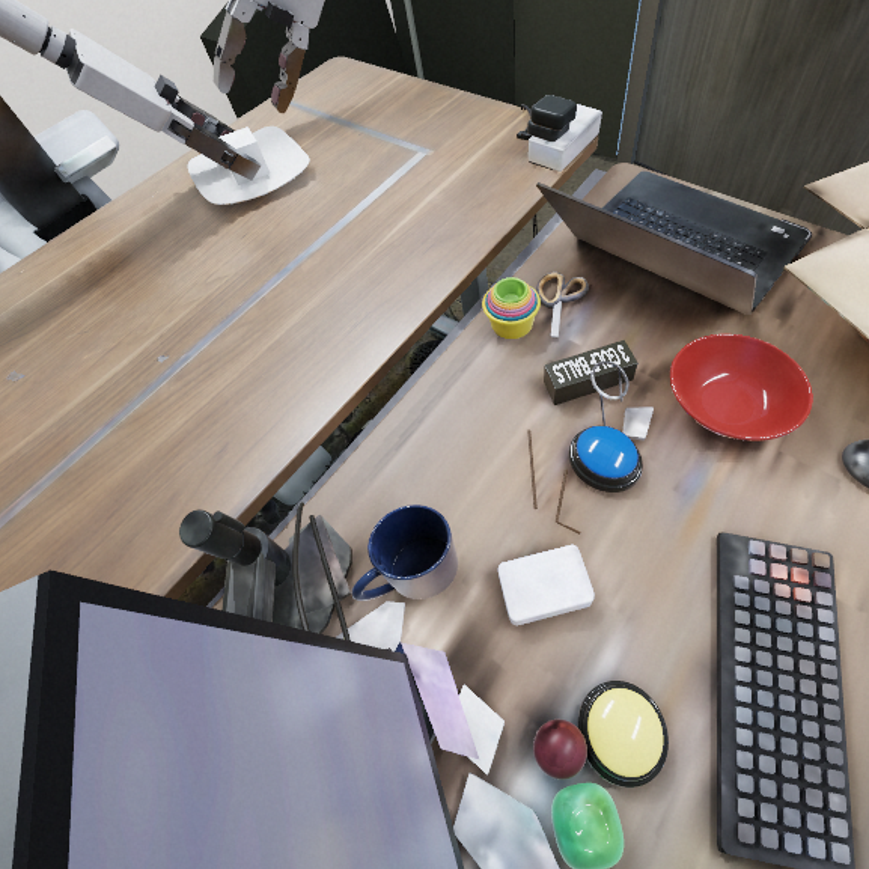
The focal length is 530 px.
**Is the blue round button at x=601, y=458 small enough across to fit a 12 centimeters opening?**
yes

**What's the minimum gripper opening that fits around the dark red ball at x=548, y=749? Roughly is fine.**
Around 5 centimeters, I'd say.

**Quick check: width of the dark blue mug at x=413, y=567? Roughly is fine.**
Probably around 9 centimeters.

